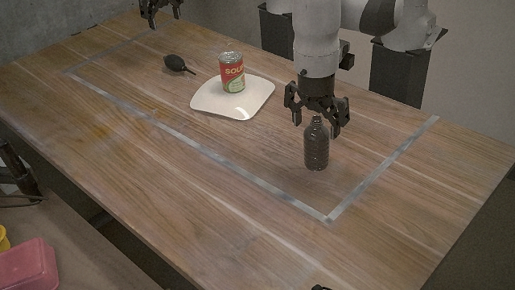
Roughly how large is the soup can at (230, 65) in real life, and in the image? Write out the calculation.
Actual span: about 11.9 cm
Endpoints: (229, 49), (234, 93)
Span in the image = sqrt((234 - 229)^2 + (93 - 49)^2) = 44 px
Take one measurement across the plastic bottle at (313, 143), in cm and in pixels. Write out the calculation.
Actual span: about 5.7 cm
Endpoints: (303, 143), (329, 143)
Span in the image = 329 - 303 = 26 px
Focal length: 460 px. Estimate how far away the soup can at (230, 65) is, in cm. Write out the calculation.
Distance = focal length * actual span / span in the image = 460 * 11.9 / 44 = 124.4 cm
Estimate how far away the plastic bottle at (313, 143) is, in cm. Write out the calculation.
Distance = focal length * actual span / span in the image = 460 * 5.7 / 26 = 100.8 cm
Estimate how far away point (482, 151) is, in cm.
108.4
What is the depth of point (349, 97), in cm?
129.2
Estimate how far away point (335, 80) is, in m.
1.360
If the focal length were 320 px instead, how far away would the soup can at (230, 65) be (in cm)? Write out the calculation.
Distance = focal length * actual span / span in the image = 320 * 11.9 / 44 = 86.5 cm
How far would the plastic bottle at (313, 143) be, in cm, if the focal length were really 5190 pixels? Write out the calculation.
Distance = focal length * actual span / span in the image = 5190 * 5.7 / 26 = 1137.8 cm
